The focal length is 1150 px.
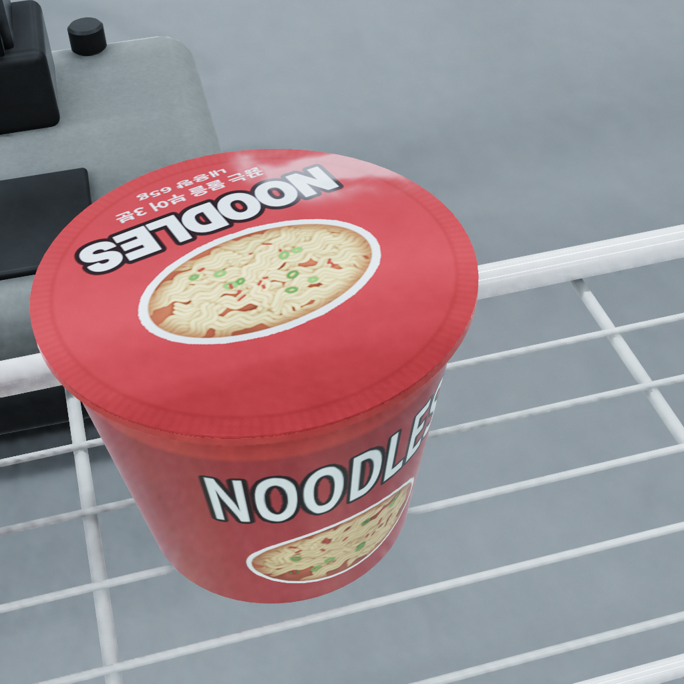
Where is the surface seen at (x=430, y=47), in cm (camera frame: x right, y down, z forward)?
(12.9, -43.1, 167.7)

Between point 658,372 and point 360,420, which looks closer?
point 360,420

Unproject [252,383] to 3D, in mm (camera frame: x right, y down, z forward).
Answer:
(-17, 8, 216)

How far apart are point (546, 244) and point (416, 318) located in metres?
1.12

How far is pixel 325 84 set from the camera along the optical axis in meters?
1.61

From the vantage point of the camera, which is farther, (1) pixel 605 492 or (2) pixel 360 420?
(1) pixel 605 492

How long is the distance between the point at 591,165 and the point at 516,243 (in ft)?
0.62

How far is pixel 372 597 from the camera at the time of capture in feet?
3.19

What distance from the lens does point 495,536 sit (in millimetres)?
1014

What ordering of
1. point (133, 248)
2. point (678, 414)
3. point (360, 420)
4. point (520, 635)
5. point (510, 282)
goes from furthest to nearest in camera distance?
point (678, 414)
point (520, 635)
point (510, 282)
point (133, 248)
point (360, 420)

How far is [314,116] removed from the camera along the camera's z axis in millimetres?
1545

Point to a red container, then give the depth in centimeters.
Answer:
[223, 376], 21.8 centimeters

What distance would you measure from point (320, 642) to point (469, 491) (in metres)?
0.21

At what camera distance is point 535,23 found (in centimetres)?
171.9

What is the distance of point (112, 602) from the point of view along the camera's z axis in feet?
3.20

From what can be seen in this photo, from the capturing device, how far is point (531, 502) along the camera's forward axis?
3.417 feet

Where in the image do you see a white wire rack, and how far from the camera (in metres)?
[652,244], 0.353 metres

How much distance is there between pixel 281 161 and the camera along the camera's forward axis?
27.2 cm

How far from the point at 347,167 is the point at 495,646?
0.73 meters
